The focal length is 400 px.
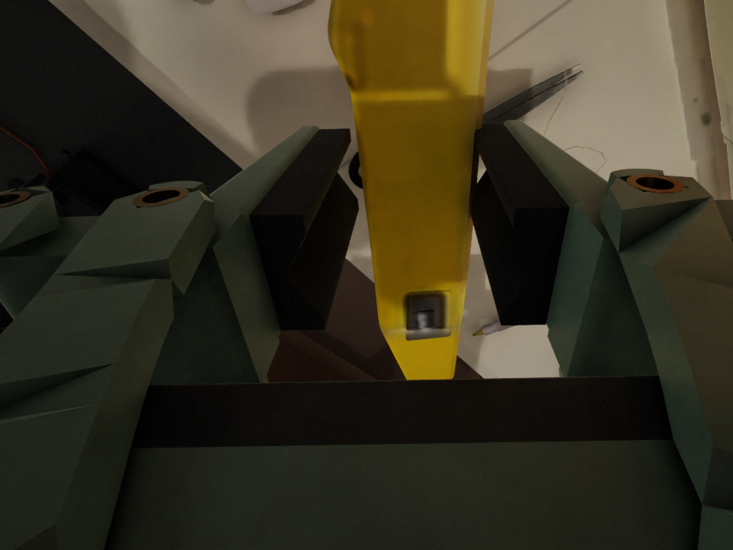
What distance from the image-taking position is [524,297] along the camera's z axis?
0.200 ft

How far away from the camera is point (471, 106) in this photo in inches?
3.41

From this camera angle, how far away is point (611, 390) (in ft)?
0.083

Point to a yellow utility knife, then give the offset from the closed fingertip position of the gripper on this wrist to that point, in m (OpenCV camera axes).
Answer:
(413, 224), offset (0.001, 0.013, 0.003)

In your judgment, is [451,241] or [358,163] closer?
[451,241]

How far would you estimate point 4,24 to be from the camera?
1.759 ft

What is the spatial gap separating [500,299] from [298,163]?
4.5cm

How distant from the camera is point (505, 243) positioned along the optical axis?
2.83 inches

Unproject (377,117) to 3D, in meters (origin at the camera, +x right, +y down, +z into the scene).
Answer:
(0.003, -0.036, 0.091)

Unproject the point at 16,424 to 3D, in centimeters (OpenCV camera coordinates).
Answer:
(-1.8, 0.8, 2.3)

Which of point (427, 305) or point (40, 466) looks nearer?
point (40, 466)

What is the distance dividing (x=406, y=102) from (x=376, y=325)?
1432mm

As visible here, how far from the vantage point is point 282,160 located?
77 mm

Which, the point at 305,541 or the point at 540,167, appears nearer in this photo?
the point at 305,541

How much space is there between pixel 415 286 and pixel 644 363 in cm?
6.9

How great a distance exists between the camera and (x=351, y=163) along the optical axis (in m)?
0.193

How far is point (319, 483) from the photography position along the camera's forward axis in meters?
0.023

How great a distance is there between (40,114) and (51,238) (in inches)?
28.73
